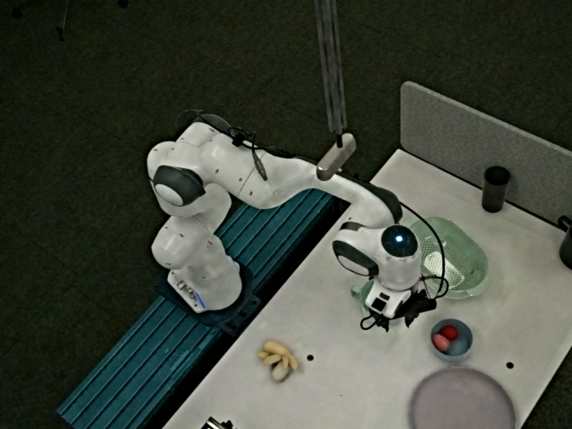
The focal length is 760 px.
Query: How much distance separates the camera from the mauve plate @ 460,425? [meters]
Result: Maybe 1.98 m.
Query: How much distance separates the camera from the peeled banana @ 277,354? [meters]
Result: Maybe 2.12 m.
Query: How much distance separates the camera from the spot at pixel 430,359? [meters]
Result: Maybe 2.09 m.
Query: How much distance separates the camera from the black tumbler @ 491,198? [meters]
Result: Maybe 2.26 m.
